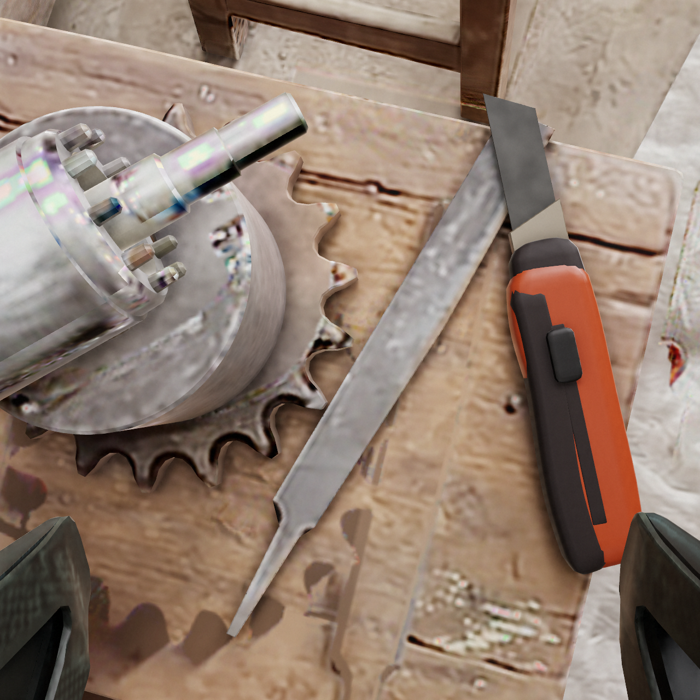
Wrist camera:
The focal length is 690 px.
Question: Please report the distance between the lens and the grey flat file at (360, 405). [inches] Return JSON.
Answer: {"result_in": 10.5}

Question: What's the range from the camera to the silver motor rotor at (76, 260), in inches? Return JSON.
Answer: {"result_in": 6.3}

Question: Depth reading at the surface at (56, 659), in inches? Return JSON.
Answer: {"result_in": 3.5}

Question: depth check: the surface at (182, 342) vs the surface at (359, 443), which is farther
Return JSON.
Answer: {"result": "surface at (359, 443)"}

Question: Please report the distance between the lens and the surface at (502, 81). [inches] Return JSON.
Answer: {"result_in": 25.5}

